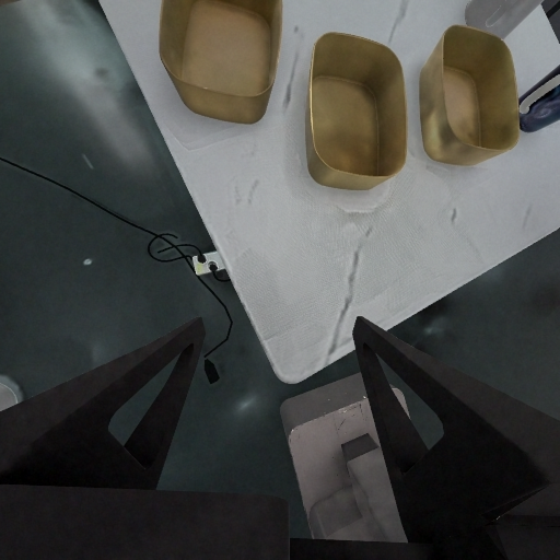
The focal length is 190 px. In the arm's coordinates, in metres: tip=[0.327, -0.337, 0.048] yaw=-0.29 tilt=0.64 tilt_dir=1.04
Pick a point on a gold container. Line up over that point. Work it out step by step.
Gold container: pixel (483, 125)
Spot straight below the gripper: (263, 309)
Error right in the picture: about 0.324 m
Error up in the picture: about 0.282 m
Picture right, in the arm's axes = (cos(yaw), sin(yaw)) = (cos(-0.29), sin(-0.29)) = (0.958, -0.286)
Picture up, in the arm's axes = (-sin(yaw), cos(yaw)) = (0.286, 0.958)
Move = error right * picture right + error up * picture up = 0.324 * (0.958, -0.286) + 0.282 * (0.286, 0.958) = (0.391, 0.177) m
New position = tip + move = (0.327, -0.337) + (0.391, 0.177) = (0.718, -0.160) m
Length of the move = sqrt(0.391^2 + 0.177^2) = 0.429 m
Already lined up (within 0.02 m)? 0.429 >= 0.02, so no
